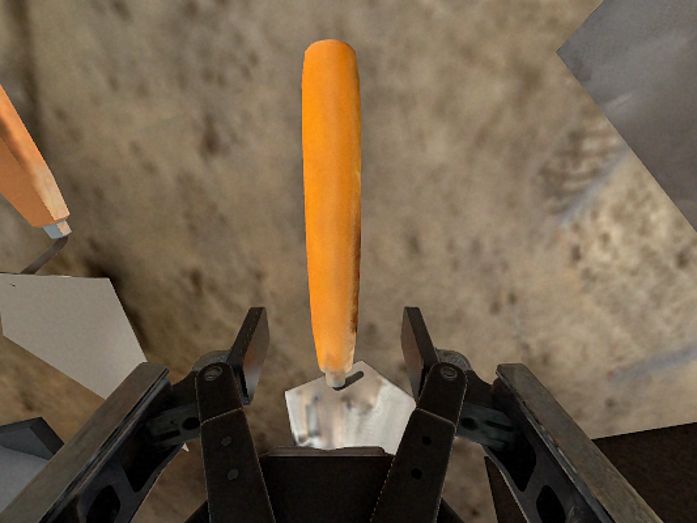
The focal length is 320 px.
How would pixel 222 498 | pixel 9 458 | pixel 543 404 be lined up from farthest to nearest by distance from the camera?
pixel 9 458 > pixel 543 404 > pixel 222 498

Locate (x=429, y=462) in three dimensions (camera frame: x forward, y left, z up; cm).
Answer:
(7.6, -1.9, -4.7)

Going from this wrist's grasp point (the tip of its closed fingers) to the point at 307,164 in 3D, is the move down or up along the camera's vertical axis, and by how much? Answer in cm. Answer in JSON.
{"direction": "up", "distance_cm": 7.3}

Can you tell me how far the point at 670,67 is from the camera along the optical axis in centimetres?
14.7

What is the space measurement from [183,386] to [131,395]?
1.7 centimetres

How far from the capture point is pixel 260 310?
140 mm

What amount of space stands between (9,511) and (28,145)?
19.0 cm

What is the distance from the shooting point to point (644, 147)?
0.568 ft

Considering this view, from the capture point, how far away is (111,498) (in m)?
0.086

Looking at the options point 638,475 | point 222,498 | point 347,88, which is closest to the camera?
point 222,498

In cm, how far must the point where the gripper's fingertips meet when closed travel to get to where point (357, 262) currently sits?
3.0

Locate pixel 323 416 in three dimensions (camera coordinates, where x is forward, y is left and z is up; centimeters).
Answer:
(24.1, 1.9, -11.5)

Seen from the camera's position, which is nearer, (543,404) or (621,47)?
(543,404)

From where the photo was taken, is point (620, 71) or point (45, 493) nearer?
point (45, 493)

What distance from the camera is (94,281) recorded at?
7.22 inches

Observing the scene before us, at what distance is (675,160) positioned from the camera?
0.171 metres

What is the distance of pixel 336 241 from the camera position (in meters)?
0.157

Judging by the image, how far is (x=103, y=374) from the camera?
216mm

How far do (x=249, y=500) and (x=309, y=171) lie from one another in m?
0.128

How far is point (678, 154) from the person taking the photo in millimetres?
169

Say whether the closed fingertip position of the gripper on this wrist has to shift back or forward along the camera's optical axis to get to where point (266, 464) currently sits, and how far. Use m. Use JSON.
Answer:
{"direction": "back", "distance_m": 0.076}

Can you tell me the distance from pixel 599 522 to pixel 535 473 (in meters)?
0.019

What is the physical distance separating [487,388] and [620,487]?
0.039 meters

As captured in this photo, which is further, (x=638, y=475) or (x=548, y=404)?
(x=638, y=475)

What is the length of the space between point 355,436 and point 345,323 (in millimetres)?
117

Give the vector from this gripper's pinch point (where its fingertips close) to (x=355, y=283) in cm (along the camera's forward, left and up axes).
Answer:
(1.0, -1.0, 1.5)

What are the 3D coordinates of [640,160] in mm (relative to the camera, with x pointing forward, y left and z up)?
(178, -158, 55)
